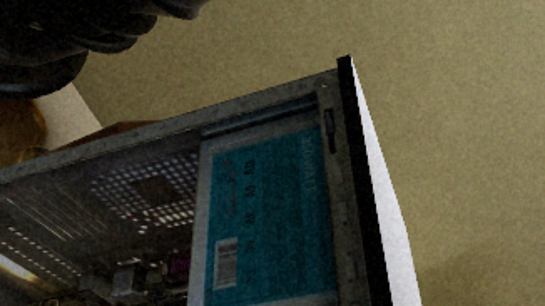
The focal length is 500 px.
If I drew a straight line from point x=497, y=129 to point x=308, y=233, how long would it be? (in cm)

49.8 centimeters

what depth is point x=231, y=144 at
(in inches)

11.0 inches

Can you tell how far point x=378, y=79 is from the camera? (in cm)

62.6 centimeters

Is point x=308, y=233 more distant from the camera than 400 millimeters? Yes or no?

No

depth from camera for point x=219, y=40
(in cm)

62.6 centimeters

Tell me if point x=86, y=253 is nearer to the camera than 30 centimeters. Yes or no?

No

